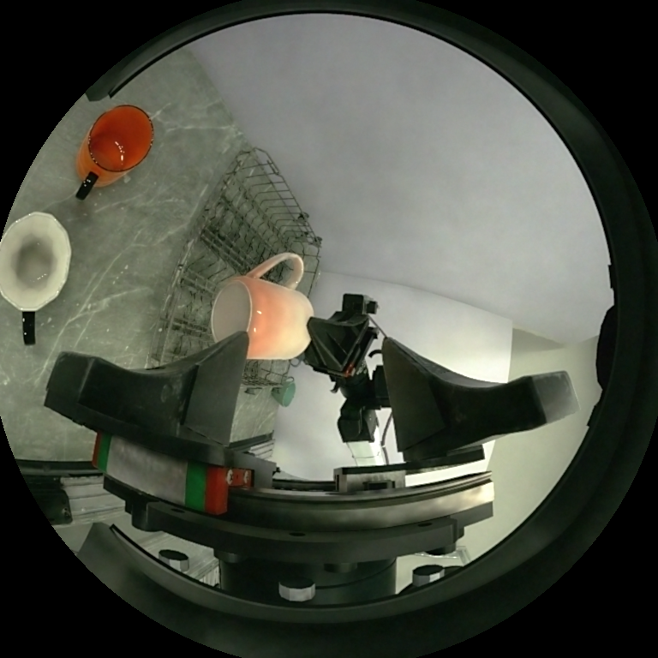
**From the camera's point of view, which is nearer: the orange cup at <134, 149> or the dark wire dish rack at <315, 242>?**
orange cup

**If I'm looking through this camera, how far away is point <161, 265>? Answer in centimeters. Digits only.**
31.3

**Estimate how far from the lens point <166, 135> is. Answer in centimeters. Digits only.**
22.2

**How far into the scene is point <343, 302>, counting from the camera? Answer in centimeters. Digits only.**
39.9

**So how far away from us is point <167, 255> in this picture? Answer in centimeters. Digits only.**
32.0

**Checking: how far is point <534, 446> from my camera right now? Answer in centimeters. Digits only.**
65.5

